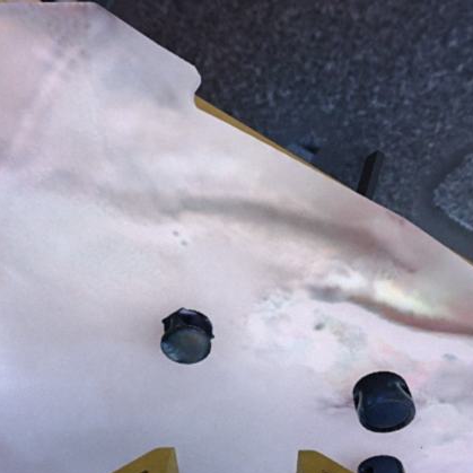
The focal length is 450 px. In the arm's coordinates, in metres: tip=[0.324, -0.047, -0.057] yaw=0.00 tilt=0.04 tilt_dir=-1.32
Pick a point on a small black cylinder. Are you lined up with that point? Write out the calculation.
Small black cylinder: pixel (190, 338)
Spot straight below the gripper: (238, 370)
Gap right in the picture ~ -0.012 m
Gap up in the picture ~ 0.021 m
Picture right, in the arm's axes = (cos(yaw), sin(yaw)) = (cos(0.00), sin(0.00)) = (1.000, 0.000)
Picture up, in the arm's axes = (-sin(yaw), cos(yaw)) = (0.000, 1.000)
Move = gap right * picture right + gap up * picture up = -0.012 * (1.000, 0.000) + 0.021 * (0.000, 1.000) = (-0.012, 0.021) m
Goal = tip + move = (0.324, -0.047) + (-0.012, 0.021) = (0.312, -0.026) m
Distance to move = sqrt((-0.012)**2 + 0.021**2) = 0.024 m
Lined up (within 0.02 m)? 0.024 >= 0.02, so no
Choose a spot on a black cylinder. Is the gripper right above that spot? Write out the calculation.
Black cylinder: pixel (386, 385)
Spot straight below the gripper: (238, 370)
Gap right in the picture ~ 0.042 m
Gap up in the picture ~ 0.001 m
Picture right, in the arm's axes = (cos(yaw), sin(yaw)) = (cos(0.00), sin(0.00)) = (1.000, 0.000)
Picture up, in the arm's axes = (-sin(yaw), cos(yaw)) = (0.000, 1.000)
Move = gap right * picture right + gap up * picture up = 0.042 * (1.000, 0.000) + 0.001 * (0.000, 1.000) = (0.042, 0.001) m
Goal = tip + move = (0.324, -0.047) + (0.042, 0.001) = (0.366, -0.046) m
Distance to move = sqrt(0.042**2 + 0.001**2) = 0.042 m
Lined up (within 0.02 m)? 0.042 >= 0.02, so no
